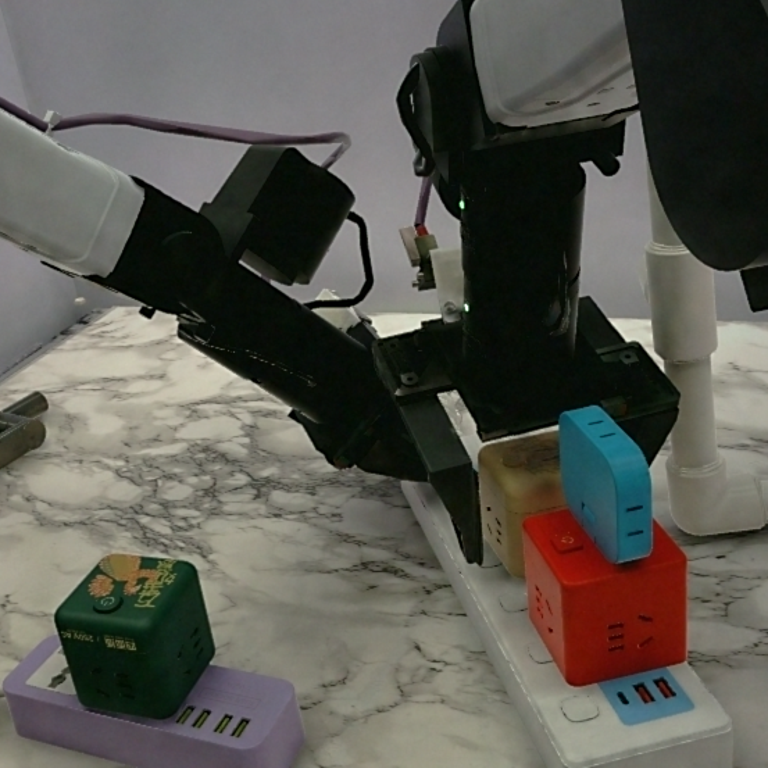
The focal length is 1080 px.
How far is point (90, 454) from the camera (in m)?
0.87
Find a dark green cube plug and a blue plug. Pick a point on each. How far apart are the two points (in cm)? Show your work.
Dark green cube plug: at (142, 628), depth ≈ 50.0 cm
Blue plug: at (600, 496), depth ≈ 47.8 cm
Difference across the image ≈ 21.7 cm
Depth difference = 50.0 - 47.8 = 2.2 cm
Total distance = √(difference across the image² + depth difference²) = √(21.7² + 2.2²) = 21.8 cm
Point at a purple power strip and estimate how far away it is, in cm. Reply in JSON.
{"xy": [257, 725], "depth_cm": 51.1}
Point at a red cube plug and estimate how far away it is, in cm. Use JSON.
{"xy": [565, 600], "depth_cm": 48.3}
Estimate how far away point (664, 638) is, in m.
0.50
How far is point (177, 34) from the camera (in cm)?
104.2
